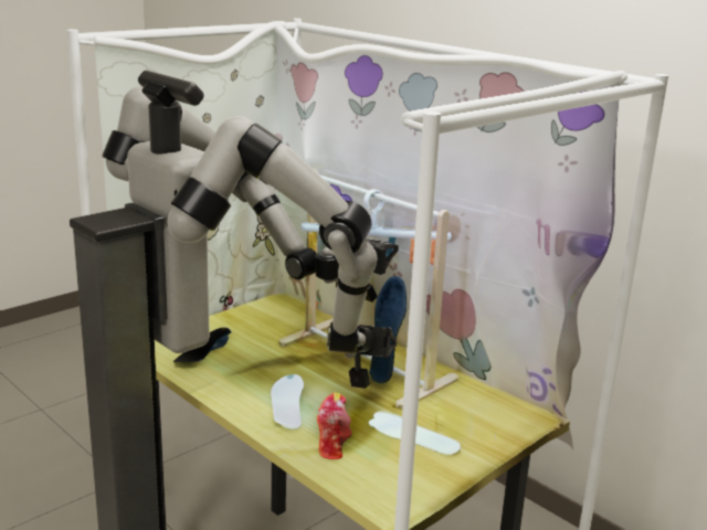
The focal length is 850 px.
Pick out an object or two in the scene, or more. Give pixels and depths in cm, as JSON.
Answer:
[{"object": "light grey insole", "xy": [282, 414], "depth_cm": 191.2}, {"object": "red insole", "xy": [334, 433], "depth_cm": 185.0}, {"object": "wooden drying rack", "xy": [442, 232], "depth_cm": 189.3}, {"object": "navy fuzzy insole", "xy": [392, 306], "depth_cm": 203.2}]

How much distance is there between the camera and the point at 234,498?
2.820 meters

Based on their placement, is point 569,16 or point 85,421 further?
point 85,421

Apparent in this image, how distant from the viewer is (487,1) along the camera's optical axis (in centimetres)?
255.4

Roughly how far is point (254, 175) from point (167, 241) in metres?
0.228

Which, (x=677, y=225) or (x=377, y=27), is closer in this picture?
(x=677, y=225)

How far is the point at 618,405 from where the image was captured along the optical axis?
8.342 feet

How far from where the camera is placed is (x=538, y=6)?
95.71 inches

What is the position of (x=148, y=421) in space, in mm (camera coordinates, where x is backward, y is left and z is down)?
(-1784, 430, 328)

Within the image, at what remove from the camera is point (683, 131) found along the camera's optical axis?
2.205m

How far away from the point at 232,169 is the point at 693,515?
173.1 centimetres

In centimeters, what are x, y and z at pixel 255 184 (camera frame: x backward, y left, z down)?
(-196.1, 22.5, -18.5)

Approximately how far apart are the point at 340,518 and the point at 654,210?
136.4 centimetres

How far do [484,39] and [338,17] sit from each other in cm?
65.8

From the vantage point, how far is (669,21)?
2.164 metres

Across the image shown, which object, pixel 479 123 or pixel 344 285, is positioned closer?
pixel 479 123

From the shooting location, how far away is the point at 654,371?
2.426m

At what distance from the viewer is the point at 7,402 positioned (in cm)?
331.9
